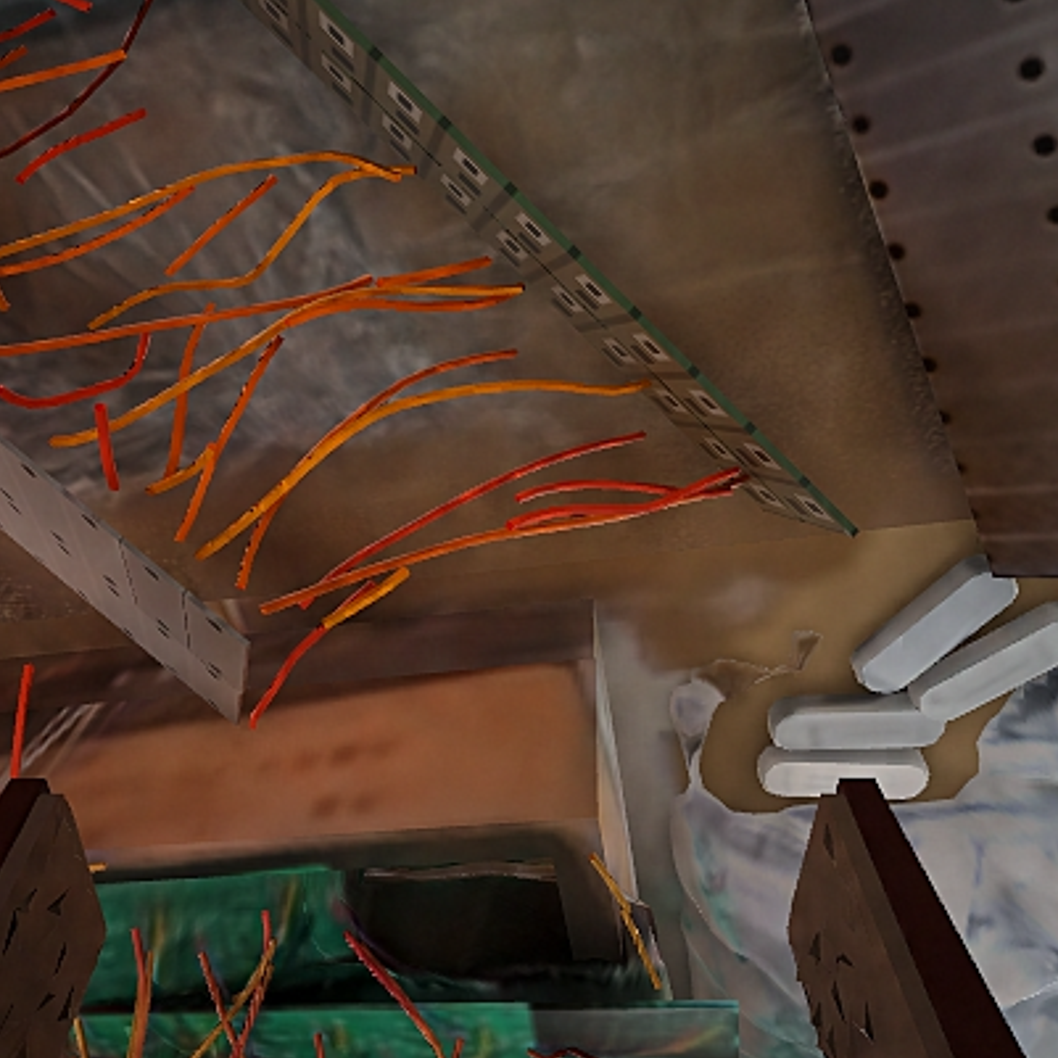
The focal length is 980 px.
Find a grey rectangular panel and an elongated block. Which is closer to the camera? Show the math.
Grey rectangular panel: pixel (225, 650), depth ≈ 20.0 cm
Elongated block: pixel (972, 584), depth ≈ 29.9 cm
Comparison: 20.0 < 29.9
Closer to the camera: grey rectangular panel
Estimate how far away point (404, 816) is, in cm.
22.7
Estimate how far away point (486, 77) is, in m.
0.25
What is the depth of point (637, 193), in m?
0.26
